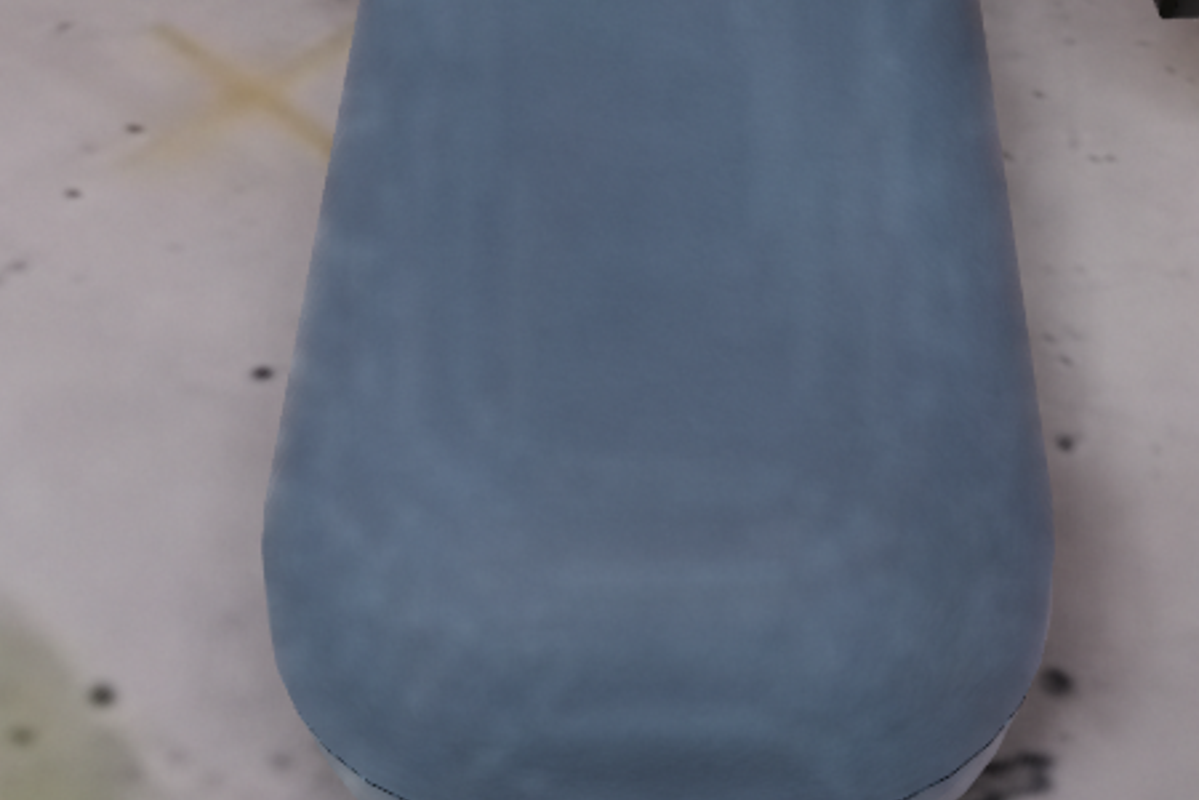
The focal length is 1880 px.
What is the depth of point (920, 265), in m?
0.145
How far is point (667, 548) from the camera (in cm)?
12.6
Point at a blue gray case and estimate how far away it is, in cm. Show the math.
Position in the image: (704, 12)
Opposite edges: (303, 300), (1022, 300)
Size in the image = 1022 - 303 = 719 px
Real size ≈ 5.6 cm
Depth = focal length · real size / size in the image = 1880 · 5.6 / 719 = 14.6 cm
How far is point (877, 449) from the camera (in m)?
0.132
